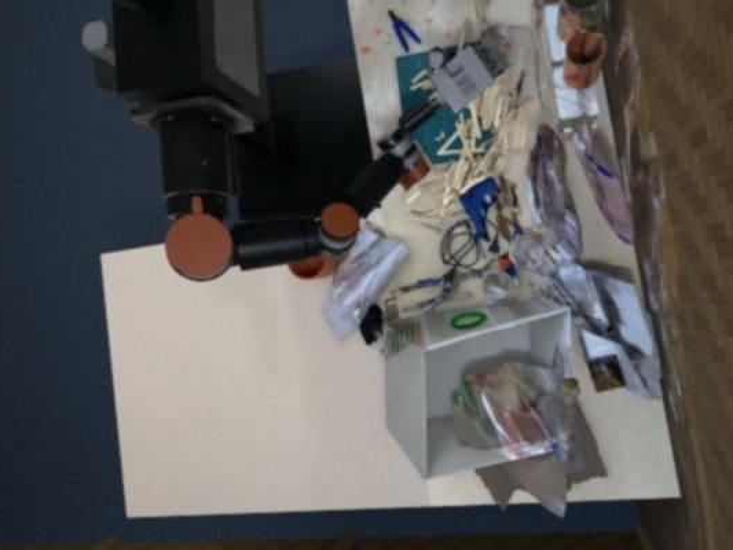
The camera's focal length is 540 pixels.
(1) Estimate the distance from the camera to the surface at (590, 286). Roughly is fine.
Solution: approx. 130 cm
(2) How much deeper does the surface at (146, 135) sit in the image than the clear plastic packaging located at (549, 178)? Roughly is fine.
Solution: approx. 135 cm
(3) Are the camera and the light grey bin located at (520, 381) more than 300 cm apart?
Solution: no
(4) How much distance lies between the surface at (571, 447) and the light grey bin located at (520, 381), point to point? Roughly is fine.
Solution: approx. 18 cm
